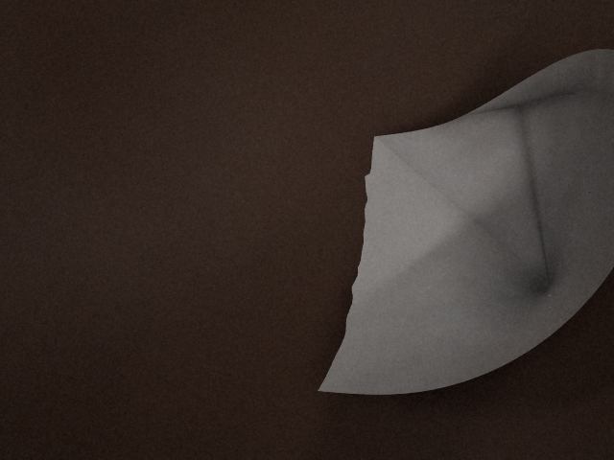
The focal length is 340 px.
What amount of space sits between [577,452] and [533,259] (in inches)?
1.70

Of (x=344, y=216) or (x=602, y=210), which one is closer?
(x=602, y=210)

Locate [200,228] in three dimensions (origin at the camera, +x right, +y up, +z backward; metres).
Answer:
(-0.036, 0.000, -0.114)

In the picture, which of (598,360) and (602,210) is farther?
(598,360)

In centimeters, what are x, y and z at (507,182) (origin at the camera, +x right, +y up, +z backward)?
(4.8, 1.1, -8.2)

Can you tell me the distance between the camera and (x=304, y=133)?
10.9 cm

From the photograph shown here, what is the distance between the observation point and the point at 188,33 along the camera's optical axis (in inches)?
5.15

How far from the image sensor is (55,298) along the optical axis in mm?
127

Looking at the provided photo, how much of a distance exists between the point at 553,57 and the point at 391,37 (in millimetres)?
44

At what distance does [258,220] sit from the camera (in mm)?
108

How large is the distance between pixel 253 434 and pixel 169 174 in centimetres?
8.8

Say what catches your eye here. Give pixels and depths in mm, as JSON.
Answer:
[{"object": "white paper", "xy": [491, 190], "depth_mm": 84}]

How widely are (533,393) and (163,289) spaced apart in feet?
0.355

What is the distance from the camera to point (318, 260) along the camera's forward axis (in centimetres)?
10.1

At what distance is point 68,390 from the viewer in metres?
0.118

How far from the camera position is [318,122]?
108mm

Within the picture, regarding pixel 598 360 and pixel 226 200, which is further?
pixel 226 200

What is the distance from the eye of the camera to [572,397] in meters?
0.078
